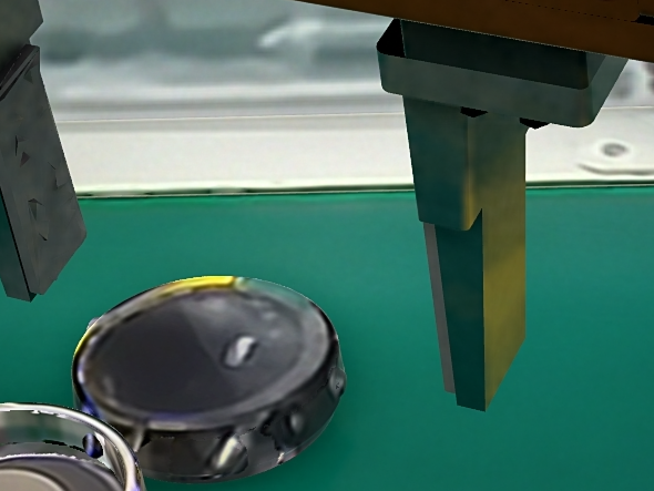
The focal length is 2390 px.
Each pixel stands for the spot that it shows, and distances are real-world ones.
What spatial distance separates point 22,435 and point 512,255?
0.381ft

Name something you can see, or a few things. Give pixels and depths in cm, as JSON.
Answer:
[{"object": "dark grey watch case", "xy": [243, 353], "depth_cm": 42.0}]

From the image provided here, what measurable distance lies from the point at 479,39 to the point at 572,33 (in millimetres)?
15

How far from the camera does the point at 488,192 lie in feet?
1.037

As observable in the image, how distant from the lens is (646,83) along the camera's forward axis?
494 mm

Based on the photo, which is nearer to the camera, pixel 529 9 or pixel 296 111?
pixel 529 9

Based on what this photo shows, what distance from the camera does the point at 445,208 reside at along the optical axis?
311 mm

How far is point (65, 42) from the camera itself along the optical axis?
498mm

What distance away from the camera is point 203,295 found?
43.5 cm

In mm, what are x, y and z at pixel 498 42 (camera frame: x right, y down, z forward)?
(20, -24, 280)

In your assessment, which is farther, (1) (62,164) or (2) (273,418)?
(2) (273,418)

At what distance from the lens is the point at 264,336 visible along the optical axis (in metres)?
0.423

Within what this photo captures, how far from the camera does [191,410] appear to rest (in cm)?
40.8

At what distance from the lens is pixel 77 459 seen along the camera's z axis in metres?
0.410

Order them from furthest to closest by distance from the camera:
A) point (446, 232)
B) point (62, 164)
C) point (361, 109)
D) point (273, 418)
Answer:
point (361, 109) > point (273, 418) > point (62, 164) > point (446, 232)

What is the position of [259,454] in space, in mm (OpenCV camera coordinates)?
(-11, 36, 405)

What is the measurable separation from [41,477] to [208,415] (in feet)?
0.100

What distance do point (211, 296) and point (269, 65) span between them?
0.080 metres
